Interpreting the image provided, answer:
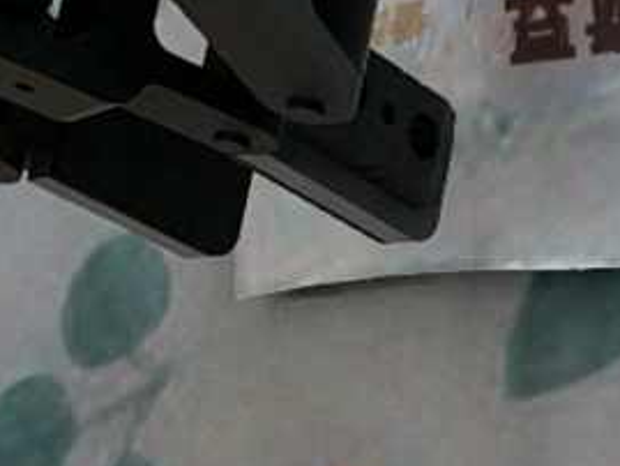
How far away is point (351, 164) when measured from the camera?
29.6 cm

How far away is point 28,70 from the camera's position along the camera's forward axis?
25.6cm

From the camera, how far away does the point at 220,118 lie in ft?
0.898

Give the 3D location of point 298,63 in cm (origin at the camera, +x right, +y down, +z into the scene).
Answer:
(-0.1, -1.9, 25.1)

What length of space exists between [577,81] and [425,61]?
3.4 cm

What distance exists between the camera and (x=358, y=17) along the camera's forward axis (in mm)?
263

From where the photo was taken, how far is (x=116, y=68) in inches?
10.36

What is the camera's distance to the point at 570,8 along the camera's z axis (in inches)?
14.44

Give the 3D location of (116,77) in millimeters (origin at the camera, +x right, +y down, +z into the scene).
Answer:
(-23, -19, 263)

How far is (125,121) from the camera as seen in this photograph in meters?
0.324

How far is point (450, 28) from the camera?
38.2 cm

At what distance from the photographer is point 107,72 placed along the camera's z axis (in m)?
0.262

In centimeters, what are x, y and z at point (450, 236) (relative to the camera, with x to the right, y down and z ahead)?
(2.4, 0.1, 37.2)
